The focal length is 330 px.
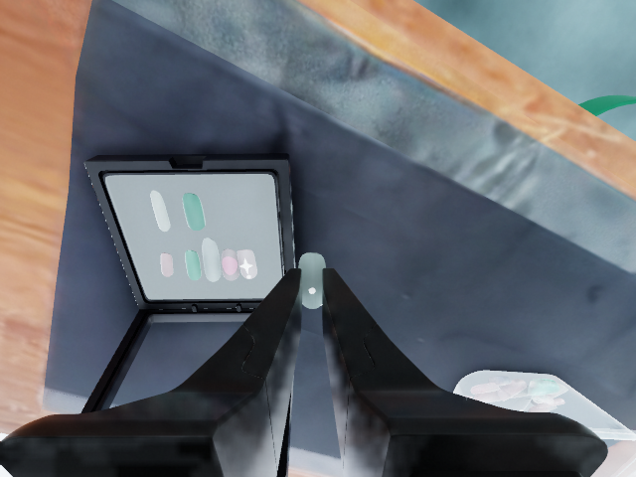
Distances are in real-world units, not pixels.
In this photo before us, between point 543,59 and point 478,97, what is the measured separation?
0.882m

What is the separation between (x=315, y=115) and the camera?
14.8 cm

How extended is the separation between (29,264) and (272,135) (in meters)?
0.163

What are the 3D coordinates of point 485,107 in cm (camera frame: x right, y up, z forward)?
(7.5, 5.9, 14.7)

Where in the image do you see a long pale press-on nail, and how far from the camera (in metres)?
[212,274], 0.177 metres

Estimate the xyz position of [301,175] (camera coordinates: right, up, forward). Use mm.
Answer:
(-8, 31, 163)

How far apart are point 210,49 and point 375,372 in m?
0.138

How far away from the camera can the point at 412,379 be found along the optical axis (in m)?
0.063

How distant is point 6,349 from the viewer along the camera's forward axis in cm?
22.4

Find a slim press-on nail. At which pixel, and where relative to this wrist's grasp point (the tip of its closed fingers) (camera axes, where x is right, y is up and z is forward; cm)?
[156,200], offset (-7.4, 3.3, 4.0)

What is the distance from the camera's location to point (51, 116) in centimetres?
14.8

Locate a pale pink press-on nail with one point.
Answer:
[246,262]

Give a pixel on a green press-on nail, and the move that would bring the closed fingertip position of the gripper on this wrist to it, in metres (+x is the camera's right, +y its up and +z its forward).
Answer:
[190,256], offset (-0.065, 0.005, 0.057)

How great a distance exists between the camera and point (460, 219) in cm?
17.6

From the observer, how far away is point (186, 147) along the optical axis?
155 mm

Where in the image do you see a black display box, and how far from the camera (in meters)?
(172, 312), 0.191 meters

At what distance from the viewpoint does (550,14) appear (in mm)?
744

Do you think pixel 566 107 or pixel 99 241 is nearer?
pixel 566 107

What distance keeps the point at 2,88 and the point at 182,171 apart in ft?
0.270

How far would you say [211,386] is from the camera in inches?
2.42

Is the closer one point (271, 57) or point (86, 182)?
point (271, 57)

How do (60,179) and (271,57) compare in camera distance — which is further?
(60,179)
